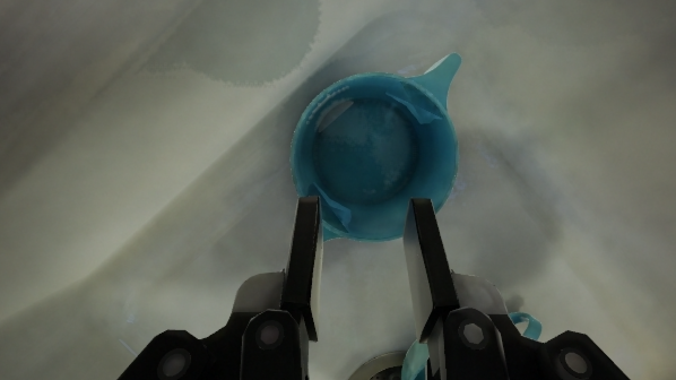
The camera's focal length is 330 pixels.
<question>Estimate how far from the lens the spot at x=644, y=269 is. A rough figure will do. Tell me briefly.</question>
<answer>Close to 23 centimeters.</answer>
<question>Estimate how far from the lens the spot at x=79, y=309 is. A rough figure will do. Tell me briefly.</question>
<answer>Close to 24 centimeters.</answer>
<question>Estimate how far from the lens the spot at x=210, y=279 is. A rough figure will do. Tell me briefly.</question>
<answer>Close to 27 centimeters.</answer>
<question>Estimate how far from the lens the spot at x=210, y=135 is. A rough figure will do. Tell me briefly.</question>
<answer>Close to 17 centimeters.</answer>
